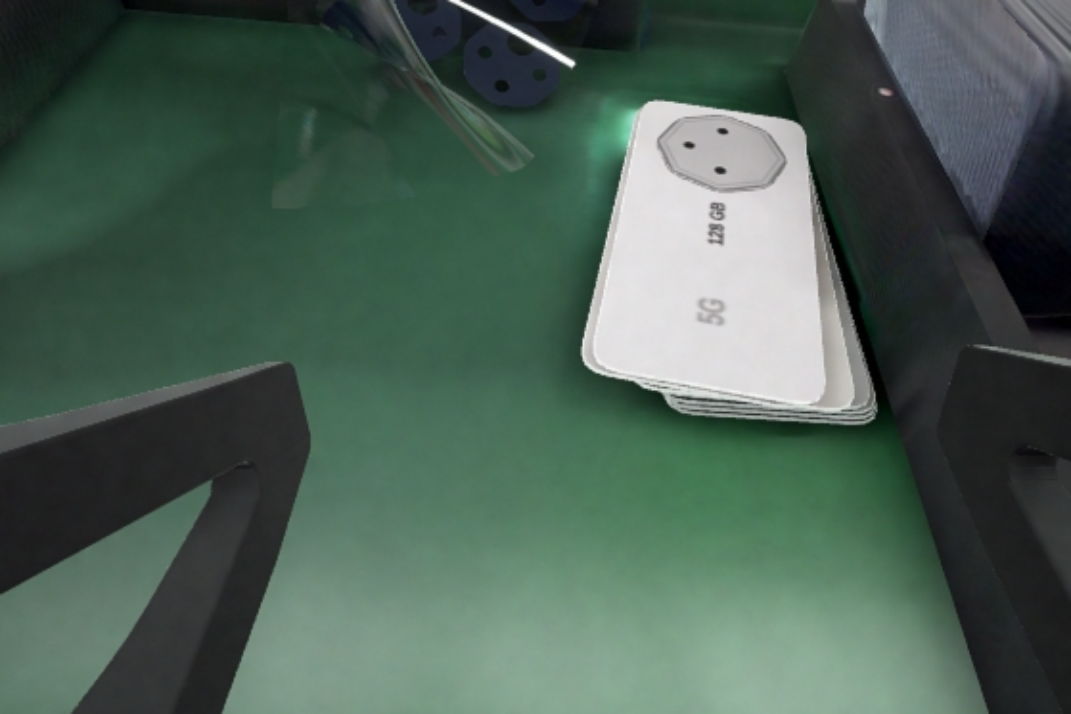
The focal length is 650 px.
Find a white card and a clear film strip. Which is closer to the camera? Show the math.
White card: at (753, 295), depth ~ 23.2 cm
Clear film strip: at (430, 14), depth ~ 33.5 cm
Compare the depths: 23.2 < 33.5
Answer: white card
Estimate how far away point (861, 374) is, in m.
0.225
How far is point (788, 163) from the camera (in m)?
0.284
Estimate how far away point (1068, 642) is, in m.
0.068
